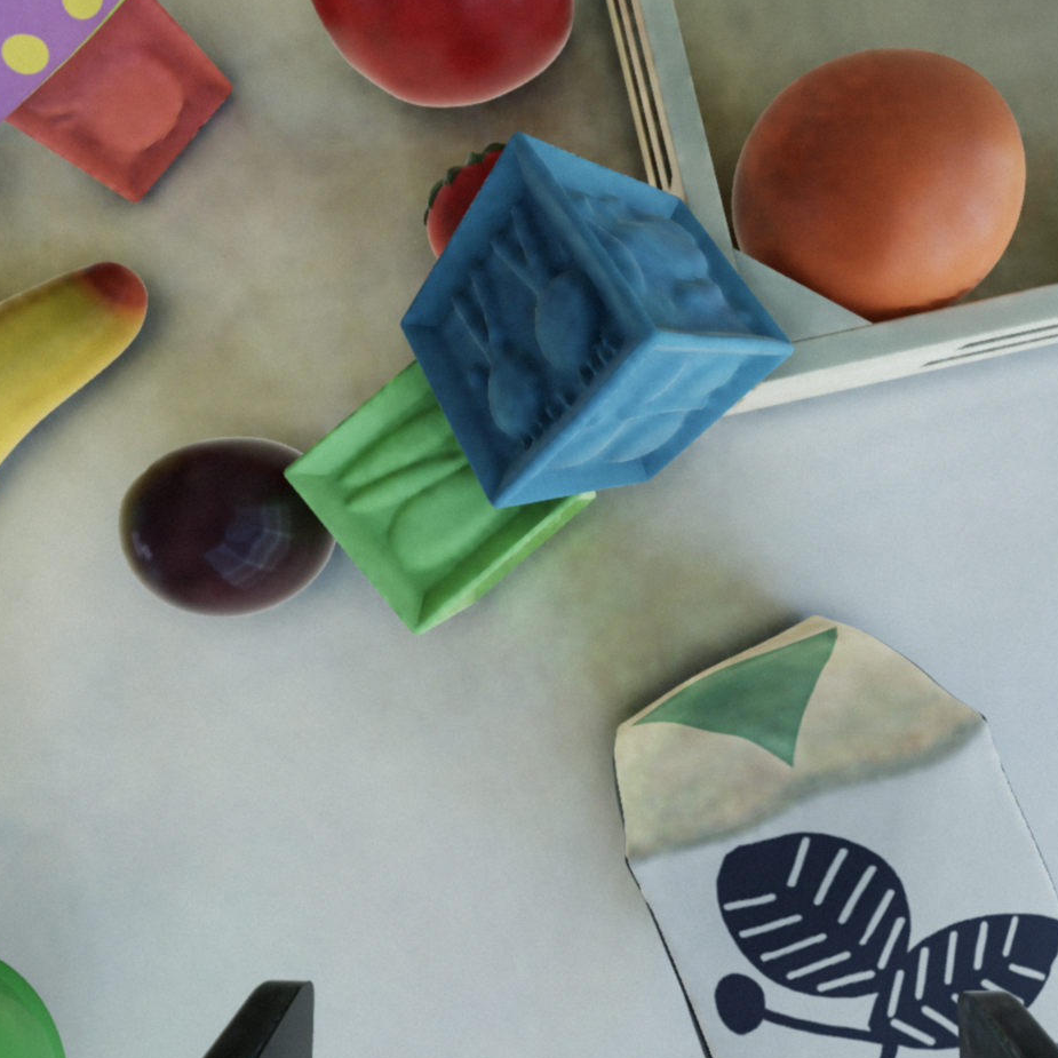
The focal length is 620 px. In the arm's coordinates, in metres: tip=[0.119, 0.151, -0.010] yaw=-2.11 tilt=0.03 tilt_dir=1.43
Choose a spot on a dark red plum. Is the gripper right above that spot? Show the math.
Dark red plum: pixel (252, 554)
Where the gripper would land: (630, 854)
Gap right in the picture ≈ -0.098 m
Gap up in the picture ≈ 0.063 m
Picture right, in the arm's axes = (cos(yaw), sin(yaw)) = (cos(-2.11), sin(-2.11)) = (-0.513, -0.858)
Picture up, in the arm's axes = (-sin(yaw), cos(yaw)) = (0.858, -0.513)
Move = gap right × picture right + gap up × picture up = -0.098 × (-0.513, -0.858) + 0.063 × (0.858, -0.513) = (0.104, 0.052) m
Goal = tip + move = (0.119, 0.151) + (0.104, 0.052) = (0.223, 0.203) m
Distance to move = √(0.104² + 0.052²) = 0.116 m
Lined up (within 0.02 m)? 0.116 ≥ 0.02, so no
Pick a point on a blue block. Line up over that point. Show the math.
Blue block: pixel (525, 328)
Where the gripper would land: (630, 854)
Gap right in the picture ≈ -0.020 m
Gap up in the picture ≈ 0.110 m
Picture right, in the arm's axes = (cos(yaw), sin(yaw)) = (cos(-2.11), sin(-2.11)) = (-0.513, -0.858)
Picture up, in the arm's axes = (-sin(yaw), cos(yaw)) = (0.858, -0.513)
Move = gap right × picture right + gap up × picture up = -0.020 × (-0.513, -0.858) + 0.110 × (0.858, -0.513) = (0.105, -0.039) m
Goal = tip + move = (0.119, 0.151) + (0.105, -0.039) = (0.224, 0.112) m
Distance to move = √(0.105² + (-0.039)²) = 0.112 m
Already lined up (within 0.02 m)? 0.112 ≥ 0.02, so no
